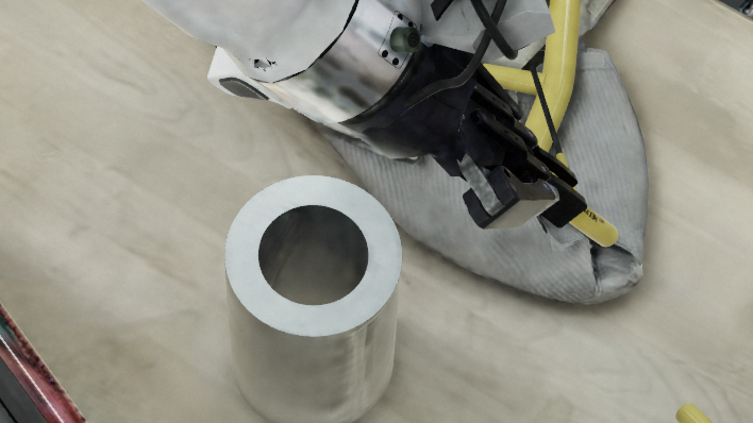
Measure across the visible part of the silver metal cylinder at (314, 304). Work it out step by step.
Actual size ≈ 9.8 cm
Opposite edges: (227, 304), (398, 304)
Apparent size = 398 − 227 = 171 px
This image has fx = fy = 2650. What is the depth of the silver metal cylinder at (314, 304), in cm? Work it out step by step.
Depth = focal length × actual size / apparent size = 2650 × 9.8 / 171 = 151.9 cm
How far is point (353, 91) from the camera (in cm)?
132.6
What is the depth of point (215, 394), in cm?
163.3
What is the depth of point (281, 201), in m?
1.516
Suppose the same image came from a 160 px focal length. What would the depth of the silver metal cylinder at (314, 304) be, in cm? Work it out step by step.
Depth = focal length × actual size / apparent size = 160 × 9.8 / 171 = 9.2 cm
